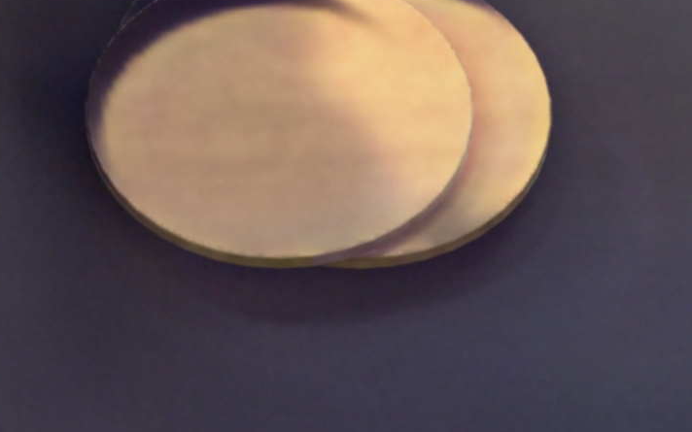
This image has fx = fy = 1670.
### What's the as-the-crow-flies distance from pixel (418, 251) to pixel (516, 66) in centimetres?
4.6 centimeters

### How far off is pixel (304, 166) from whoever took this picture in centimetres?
28.2 centimeters

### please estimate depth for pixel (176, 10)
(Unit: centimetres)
30.4 centimeters

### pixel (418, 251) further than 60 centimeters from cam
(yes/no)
No

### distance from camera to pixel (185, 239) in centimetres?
27.3 centimeters

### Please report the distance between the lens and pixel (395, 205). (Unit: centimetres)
27.8 centimeters

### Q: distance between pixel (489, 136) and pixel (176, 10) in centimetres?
6.2 centimeters

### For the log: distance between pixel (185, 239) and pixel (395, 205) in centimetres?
3.5 centimeters

